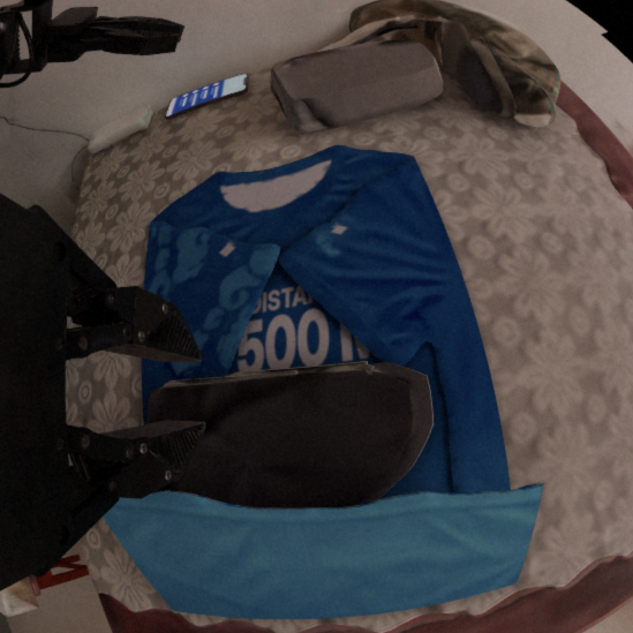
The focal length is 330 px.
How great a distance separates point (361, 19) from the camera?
0.45 meters

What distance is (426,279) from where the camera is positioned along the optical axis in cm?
32.5

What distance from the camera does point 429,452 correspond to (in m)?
0.27

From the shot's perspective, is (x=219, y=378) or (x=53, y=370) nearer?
(x=53, y=370)

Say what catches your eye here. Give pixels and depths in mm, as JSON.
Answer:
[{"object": "white power bank", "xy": [102, 143], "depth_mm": 528}, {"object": "crumpled bag", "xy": [449, 31], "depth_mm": 391}, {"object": "smartphone", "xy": [219, 95], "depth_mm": 511}]

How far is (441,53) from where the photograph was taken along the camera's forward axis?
0.45 metres

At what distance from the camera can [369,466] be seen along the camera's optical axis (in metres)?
0.22

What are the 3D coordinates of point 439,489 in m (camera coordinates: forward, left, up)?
(0.257, -0.112, -0.152)

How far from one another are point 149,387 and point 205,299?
0.12 m

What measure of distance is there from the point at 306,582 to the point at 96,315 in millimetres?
255

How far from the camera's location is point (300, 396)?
250 mm

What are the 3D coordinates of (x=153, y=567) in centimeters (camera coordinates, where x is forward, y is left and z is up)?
(22.2, 15.4, -23.0)

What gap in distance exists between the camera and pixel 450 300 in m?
0.31

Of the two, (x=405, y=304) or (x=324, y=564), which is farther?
(x=405, y=304)

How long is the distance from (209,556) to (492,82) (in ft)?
2.20

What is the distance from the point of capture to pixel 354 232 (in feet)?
1.16

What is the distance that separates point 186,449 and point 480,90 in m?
0.56

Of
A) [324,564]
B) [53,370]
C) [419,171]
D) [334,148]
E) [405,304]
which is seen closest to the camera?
[53,370]
